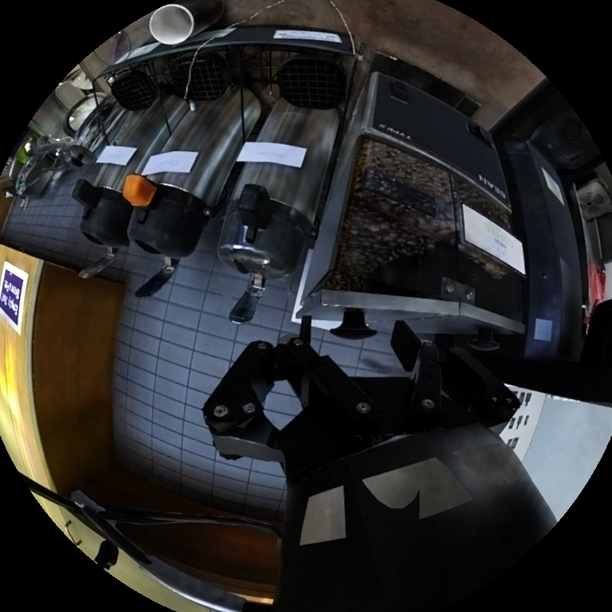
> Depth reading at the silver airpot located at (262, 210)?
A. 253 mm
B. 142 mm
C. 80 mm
A.
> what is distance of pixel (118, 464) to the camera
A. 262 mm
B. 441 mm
B.
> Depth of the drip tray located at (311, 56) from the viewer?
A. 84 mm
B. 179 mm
B.
